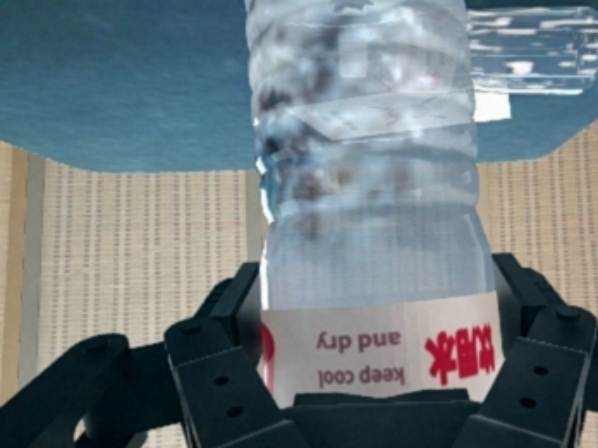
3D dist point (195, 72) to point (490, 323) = 37.3 centimetres
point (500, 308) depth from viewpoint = 12.9 centimetres
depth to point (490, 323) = 12.1 centimetres
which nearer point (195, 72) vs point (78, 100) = point (195, 72)
